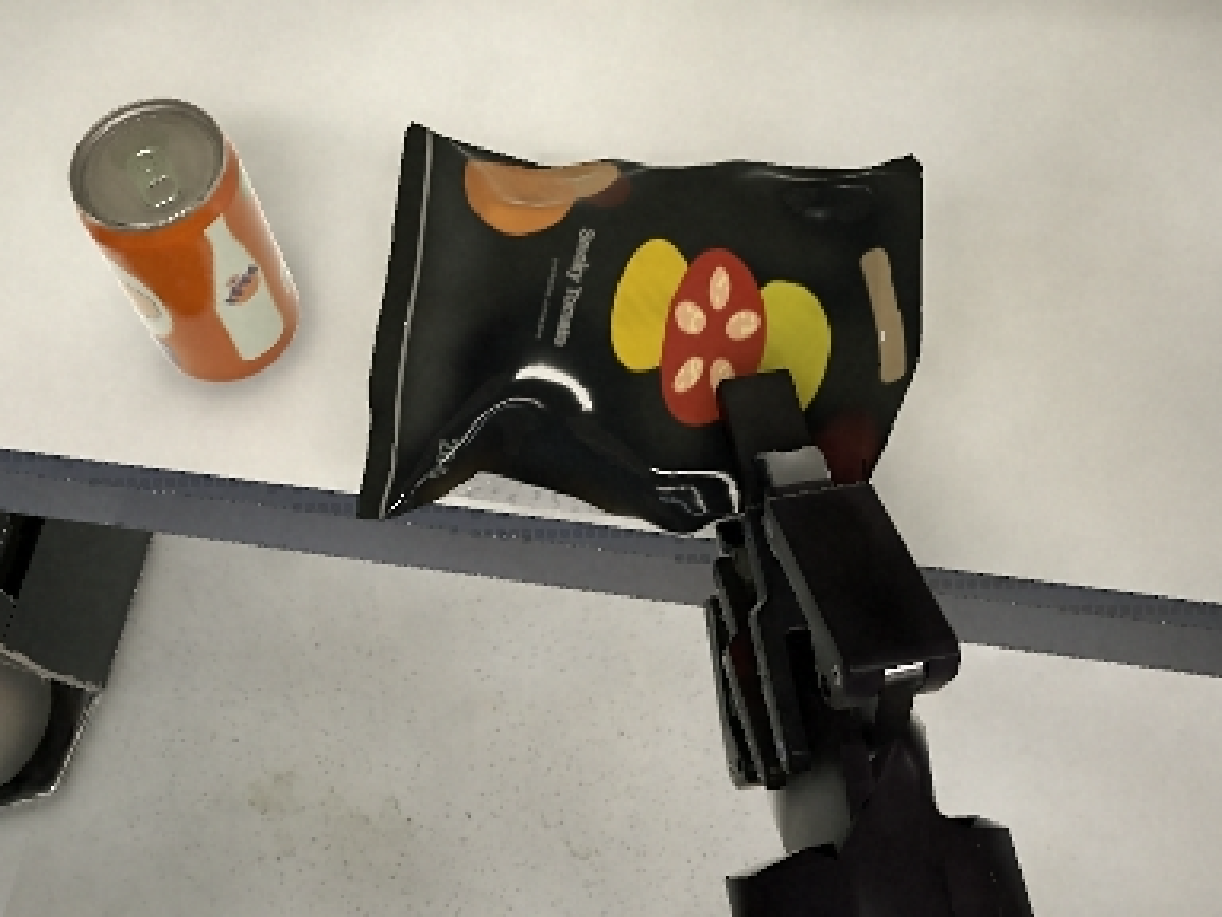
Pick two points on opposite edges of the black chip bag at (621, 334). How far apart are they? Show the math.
Physical size ≈ 15.7 cm
Endpoints: (378, 319), (919, 354)
Size in pixels = √((919 - 378)² + (354 - 319)²) = 542 px
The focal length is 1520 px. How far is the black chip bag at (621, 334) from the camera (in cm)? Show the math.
Distance = focal length · physical size / size in pixels = 1520 · 15.7 / 542 = 44.0 cm
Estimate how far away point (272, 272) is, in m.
0.548
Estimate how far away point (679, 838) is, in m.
1.119
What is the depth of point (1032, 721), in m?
1.121
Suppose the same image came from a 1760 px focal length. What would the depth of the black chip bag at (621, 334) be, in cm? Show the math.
Distance = focal length · physical size / size in pixels = 1760 · 15.7 / 542 = 51.0 cm
